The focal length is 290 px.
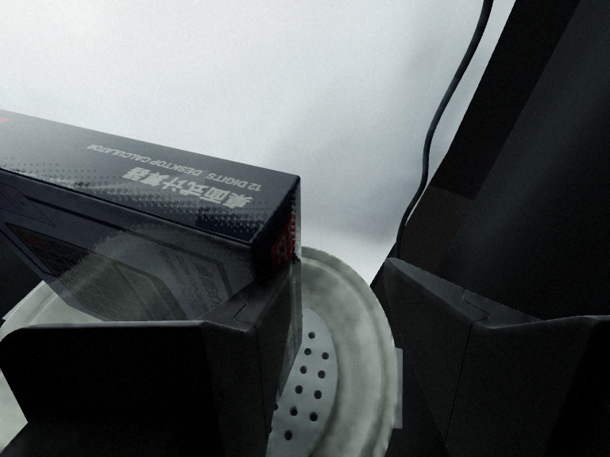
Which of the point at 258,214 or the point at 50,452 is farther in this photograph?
the point at 258,214

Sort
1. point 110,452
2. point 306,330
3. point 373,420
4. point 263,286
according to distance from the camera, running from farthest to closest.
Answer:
point 306,330 → point 373,420 → point 263,286 → point 110,452

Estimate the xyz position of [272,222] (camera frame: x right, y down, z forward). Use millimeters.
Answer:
(-10, -2, 87)

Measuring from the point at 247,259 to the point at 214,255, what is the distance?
1.3cm

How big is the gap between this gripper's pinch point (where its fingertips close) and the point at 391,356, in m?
0.135

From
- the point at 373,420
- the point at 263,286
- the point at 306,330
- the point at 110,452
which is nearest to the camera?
the point at 110,452

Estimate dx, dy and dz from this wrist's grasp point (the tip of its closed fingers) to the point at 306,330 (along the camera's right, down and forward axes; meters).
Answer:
(-0.011, 0.079, 0.157)

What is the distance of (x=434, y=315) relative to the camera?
0.073 meters

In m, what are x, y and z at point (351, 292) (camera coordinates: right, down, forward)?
(0.042, 0.058, 0.260)

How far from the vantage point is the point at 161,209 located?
8.9 cm

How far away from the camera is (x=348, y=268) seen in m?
0.266

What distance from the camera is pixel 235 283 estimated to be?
96 millimetres

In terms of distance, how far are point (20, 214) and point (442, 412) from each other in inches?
7.31

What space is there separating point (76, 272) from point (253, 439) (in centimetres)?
16.0

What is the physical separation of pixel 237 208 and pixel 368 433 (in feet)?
0.588

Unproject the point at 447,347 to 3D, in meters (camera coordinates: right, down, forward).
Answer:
(0.034, 0.029, 0.069)

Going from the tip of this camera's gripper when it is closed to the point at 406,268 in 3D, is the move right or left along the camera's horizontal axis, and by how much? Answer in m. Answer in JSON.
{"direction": "right", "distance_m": 0.021}

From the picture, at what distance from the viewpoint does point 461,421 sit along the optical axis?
0.065m

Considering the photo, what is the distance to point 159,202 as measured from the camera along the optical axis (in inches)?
3.58

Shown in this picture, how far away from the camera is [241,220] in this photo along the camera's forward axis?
0.280 ft

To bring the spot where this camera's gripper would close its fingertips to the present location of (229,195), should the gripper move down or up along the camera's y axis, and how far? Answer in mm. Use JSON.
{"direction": "up", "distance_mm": 28}

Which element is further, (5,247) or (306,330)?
(5,247)

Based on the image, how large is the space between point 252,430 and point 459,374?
0.047 metres

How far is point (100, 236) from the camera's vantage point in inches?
4.55

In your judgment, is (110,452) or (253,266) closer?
(110,452)

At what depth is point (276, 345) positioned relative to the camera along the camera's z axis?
0.080 metres

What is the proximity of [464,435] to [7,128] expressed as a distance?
0.665 feet
